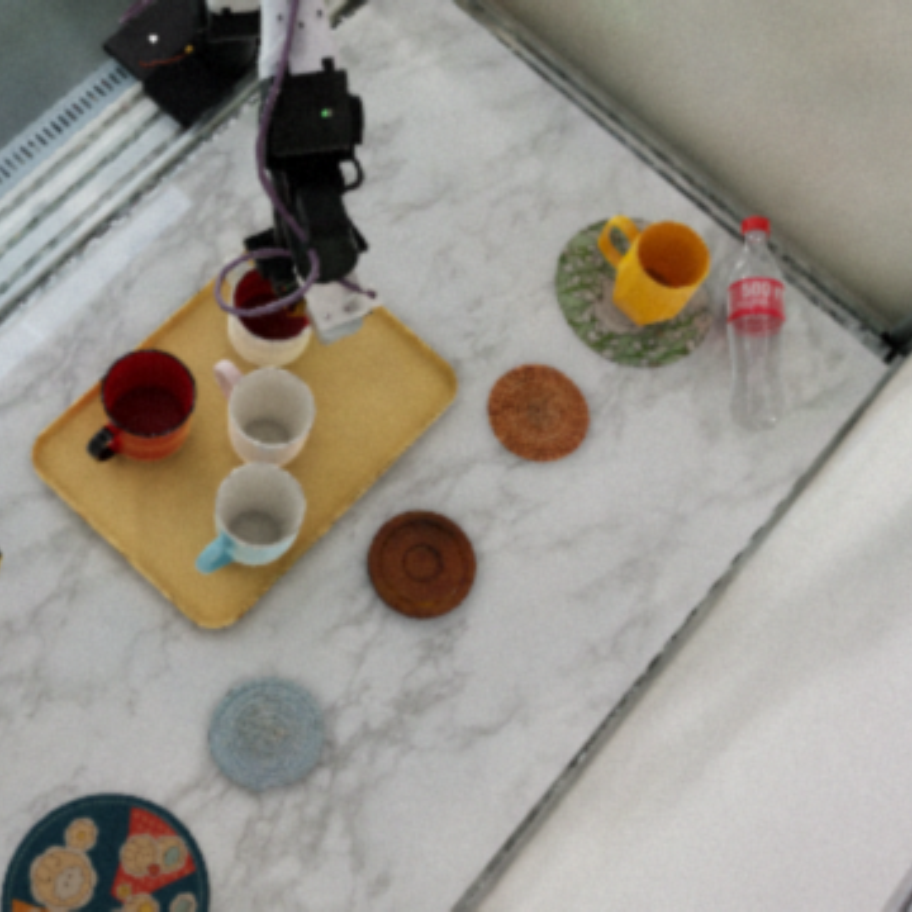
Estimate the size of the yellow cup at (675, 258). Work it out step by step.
Physical size ≈ 9.6 cm
Opposite edges: (618, 274), (709, 250)
Size in pixels = sqrt((709 - 618)^2 + (274 - 250)^2) = 94 px
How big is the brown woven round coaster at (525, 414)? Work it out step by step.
Physical size ≈ 10.9 cm
Opposite edges: (501, 377), (575, 450)
Size in pixels = sqrt((575 - 501)^2 + (450 - 377)^2) = 104 px
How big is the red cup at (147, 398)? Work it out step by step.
Physical size ≈ 11.0 cm
Opposite edges: (133, 458), (159, 350)
Size in pixels = sqrt((159 - 133)^2 + (458 - 350)^2) = 111 px
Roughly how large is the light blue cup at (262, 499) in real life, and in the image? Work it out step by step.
Physical size ≈ 9.6 cm
Opposite edges: (242, 562), (273, 465)
Size in pixels = sqrt((273 - 242)^2 + (562 - 465)^2) = 102 px
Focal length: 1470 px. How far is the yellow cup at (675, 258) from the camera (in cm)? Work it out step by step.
Distance = focal length * physical size / size in pixels = 1470 * 9.6 / 94 = 150.1 cm
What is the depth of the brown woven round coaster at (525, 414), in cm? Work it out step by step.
Distance = focal length * physical size / size in pixels = 1470 * 10.9 / 104 = 154.1 cm
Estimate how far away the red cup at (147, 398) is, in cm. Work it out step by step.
Distance = focal length * physical size / size in pixels = 1470 * 11.0 / 111 = 145.7 cm
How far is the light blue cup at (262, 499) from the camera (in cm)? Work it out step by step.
Distance = focal length * physical size / size in pixels = 1470 * 9.6 / 102 = 138.4 cm
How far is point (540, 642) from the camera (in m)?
1.467
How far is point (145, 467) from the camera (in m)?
1.458
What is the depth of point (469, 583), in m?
1.465
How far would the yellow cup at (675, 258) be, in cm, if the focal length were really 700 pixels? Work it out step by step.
Distance = focal length * physical size / size in pixels = 700 * 9.6 / 94 = 71.5 cm
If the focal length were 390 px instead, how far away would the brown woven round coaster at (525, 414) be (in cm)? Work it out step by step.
Distance = focal length * physical size / size in pixels = 390 * 10.9 / 104 = 40.9 cm
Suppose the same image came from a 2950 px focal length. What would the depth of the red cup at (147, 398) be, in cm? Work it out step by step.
Distance = focal length * physical size / size in pixels = 2950 * 11.0 / 111 = 292.3 cm
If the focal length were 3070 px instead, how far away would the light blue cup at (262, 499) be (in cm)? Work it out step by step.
Distance = focal length * physical size / size in pixels = 3070 * 9.6 / 102 = 288.9 cm
